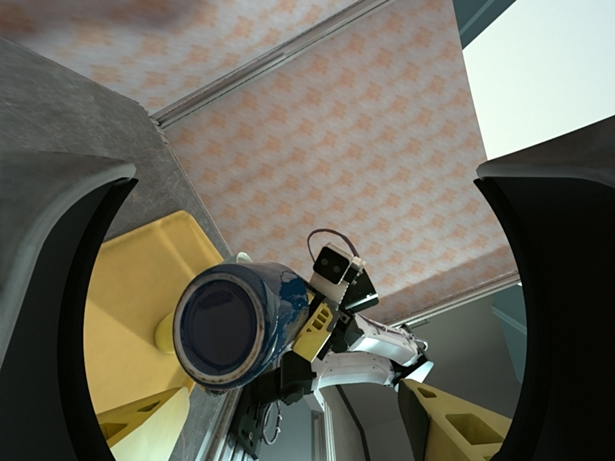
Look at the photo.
In the comparison between the point at (339,361) and the point at (225,357), the closer to the camera is the point at (225,357).
As far as I can tell, the point at (147,172) is 18 in from the camera.
Looking through the camera, the dark blue mug at (252,299) is about 5 in away.
The estimated distance from the point at (339,361) to the dark blue mug at (252,299) is 17 in.
The z-distance from the camera to the point at (118,42) is 14 in.
As the crow flies, the point at (147,172) to the point at (173,254) is 8 in.
The camera sees the point at (308,261) at a depth of 29 in.
In camera coordinates, the point at (173,254) has a depth of 16 in.
